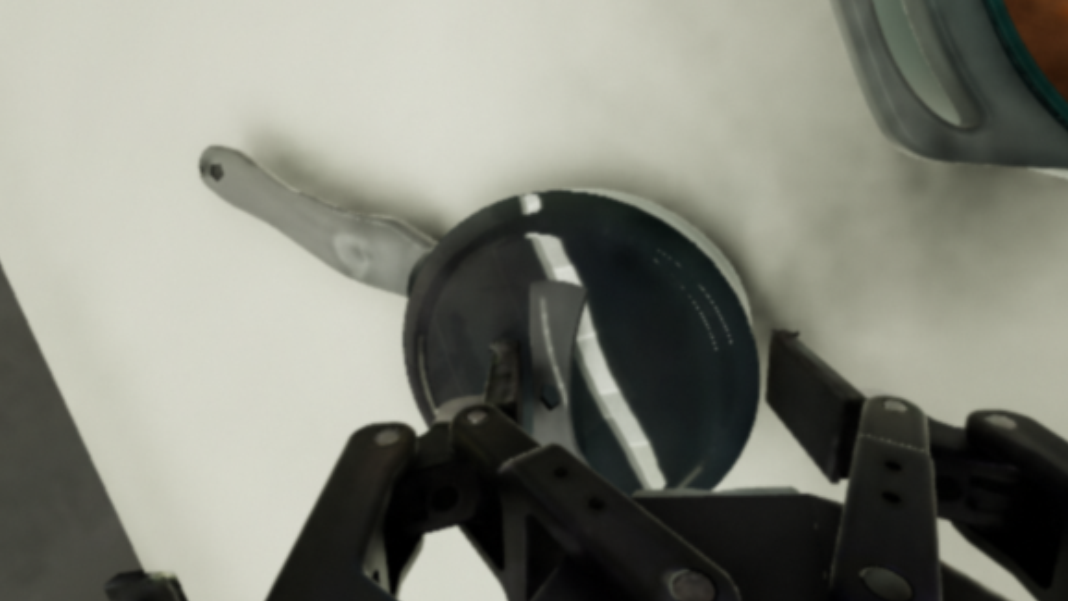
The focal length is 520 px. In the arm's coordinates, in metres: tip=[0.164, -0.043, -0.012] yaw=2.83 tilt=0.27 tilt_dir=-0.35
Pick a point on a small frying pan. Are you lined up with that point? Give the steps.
Small frying pan: at (396, 246)
Where the gripper would land: (641, 336)
Gap right in the picture: about -0.082 m
Gap up in the picture: about 0.033 m
Picture right, in the arm's axes = (cos(yaw), sin(yaw)) = (cos(2.83), sin(2.83)) = (-0.952, 0.307)
Picture up, in the arm's axes = (-sin(yaw), cos(yaw)) = (-0.307, -0.952)
Move = gap right * picture right + gap up * picture up = -0.082 * (-0.952, 0.307) + 0.033 * (-0.307, -0.952) = (0.068, -0.057) m
Target = tip + move = (0.164, -0.043) + (0.068, -0.057) = (0.232, -0.100) m
Distance to move = sqrt(0.068^2 + (-0.057)^2) = 0.089 m
Lined up (within 0.02 m)? 0.089 >= 0.02, so no
